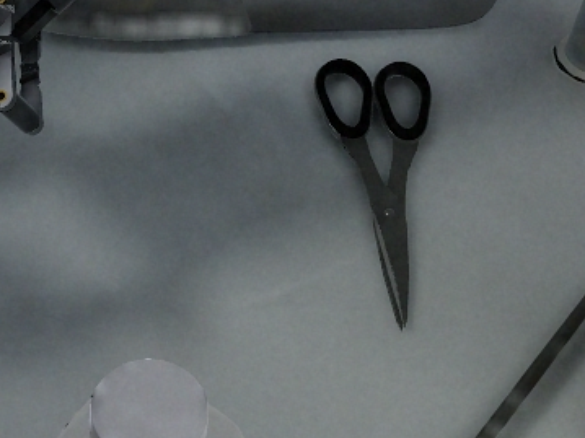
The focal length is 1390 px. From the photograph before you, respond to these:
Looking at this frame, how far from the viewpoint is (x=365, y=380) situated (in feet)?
2.303

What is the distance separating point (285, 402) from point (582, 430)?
0.153m

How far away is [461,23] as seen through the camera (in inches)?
33.71

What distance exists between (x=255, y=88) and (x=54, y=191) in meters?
0.135

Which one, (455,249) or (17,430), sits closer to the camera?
(17,430)

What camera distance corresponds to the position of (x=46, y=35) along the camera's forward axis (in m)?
0.812

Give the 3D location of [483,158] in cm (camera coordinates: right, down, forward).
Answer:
(11.0, -3.5, 79.9)

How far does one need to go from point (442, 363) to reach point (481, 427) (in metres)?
0.040

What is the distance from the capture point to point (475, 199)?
780mm

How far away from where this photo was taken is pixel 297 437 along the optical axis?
67.8 centimetres

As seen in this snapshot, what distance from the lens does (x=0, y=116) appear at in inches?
30.44

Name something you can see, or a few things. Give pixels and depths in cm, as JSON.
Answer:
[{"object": "black handled scissors", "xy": [395, 207], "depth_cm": 76.1}, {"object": "large silver knife", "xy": [251, 4], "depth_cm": 83.6}]

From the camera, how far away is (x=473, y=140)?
80.6cm

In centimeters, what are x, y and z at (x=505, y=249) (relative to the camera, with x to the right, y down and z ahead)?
(11.8, 1.7, 76.2)

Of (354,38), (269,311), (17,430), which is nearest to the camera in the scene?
(17,430)

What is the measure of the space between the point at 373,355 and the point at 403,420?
0.039m

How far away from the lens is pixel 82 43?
81.2 cm

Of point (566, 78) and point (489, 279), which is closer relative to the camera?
point (489, 279)
